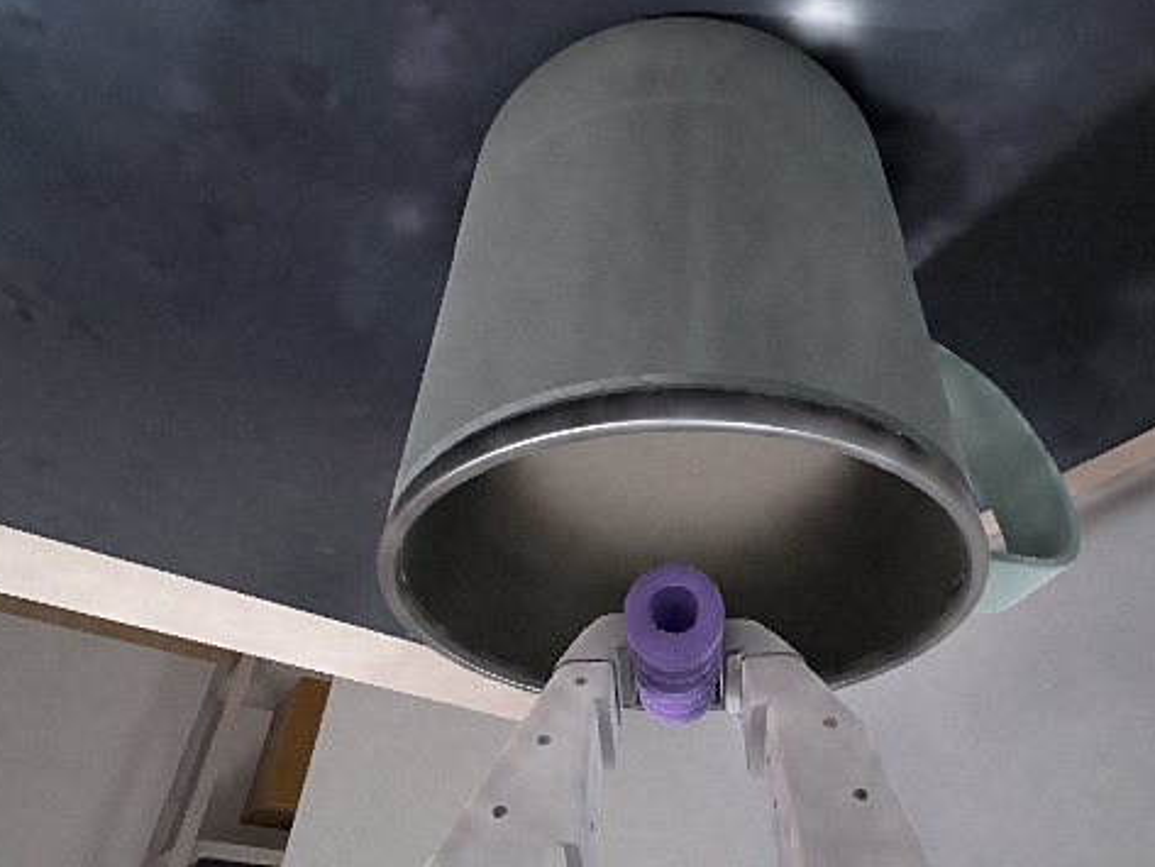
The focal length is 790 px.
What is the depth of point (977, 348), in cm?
20.8
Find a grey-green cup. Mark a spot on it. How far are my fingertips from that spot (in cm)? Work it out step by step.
Where the fingertips would meet: at (724, 628), depth ≈ 11.8 cm
Grey-green cup: at (706, 387), depth ≈ 8.7 cm
Ahead = object depth − fingertip depth = 8.7 − 11.8 = -3.1 cm
Right of the fingertips ≈ -0.4 cm
Down from the fingertips ≈ -3.5 cm
Total distance = √(ahead² + right² + down²) = √((-3.1)² + (-0.4)² + (-3.5)²) = 4.7 cm
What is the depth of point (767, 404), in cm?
8.5
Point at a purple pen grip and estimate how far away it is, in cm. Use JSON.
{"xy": [687, 619], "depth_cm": 11.0}
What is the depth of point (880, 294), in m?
0.108
